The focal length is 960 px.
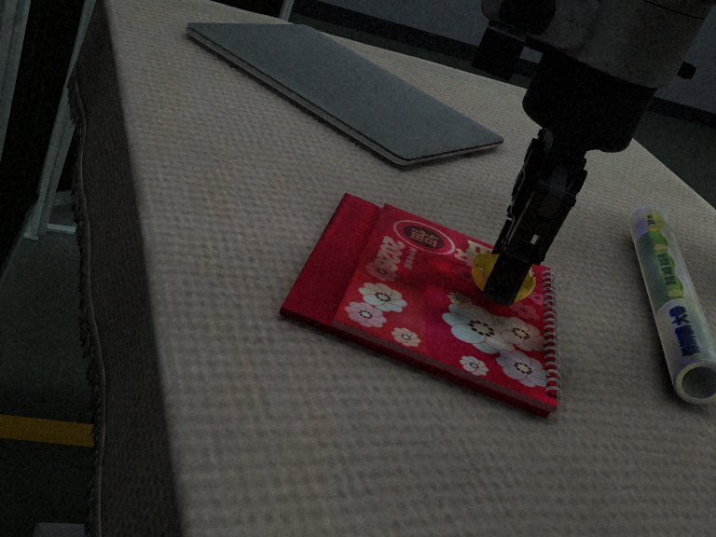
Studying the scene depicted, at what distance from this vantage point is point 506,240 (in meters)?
0.616

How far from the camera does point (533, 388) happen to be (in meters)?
0.606

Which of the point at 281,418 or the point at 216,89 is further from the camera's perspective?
the point at 216,89

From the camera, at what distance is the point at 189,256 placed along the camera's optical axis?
0.625 meters

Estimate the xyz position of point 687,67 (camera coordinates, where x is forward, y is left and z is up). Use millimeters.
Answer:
(596, -206, 125)

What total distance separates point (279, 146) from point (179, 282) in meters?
0.277

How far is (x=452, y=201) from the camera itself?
0.874 m

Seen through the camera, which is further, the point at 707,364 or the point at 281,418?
the point at 707,364

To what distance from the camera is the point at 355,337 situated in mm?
596

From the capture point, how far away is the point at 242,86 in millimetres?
946

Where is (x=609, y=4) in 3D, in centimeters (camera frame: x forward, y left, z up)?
(55.6, -14.6, 15.4)

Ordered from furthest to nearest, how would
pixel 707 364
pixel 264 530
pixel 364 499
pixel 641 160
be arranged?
pixel 641 160 > pixel 707 364 > pixel 364 499 > pixel 264 530

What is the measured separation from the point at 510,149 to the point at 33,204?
113.4cm

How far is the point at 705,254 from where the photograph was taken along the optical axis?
0.996m

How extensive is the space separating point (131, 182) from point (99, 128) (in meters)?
0.198

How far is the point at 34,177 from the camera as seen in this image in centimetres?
179.7

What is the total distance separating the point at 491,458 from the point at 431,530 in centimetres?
8.5
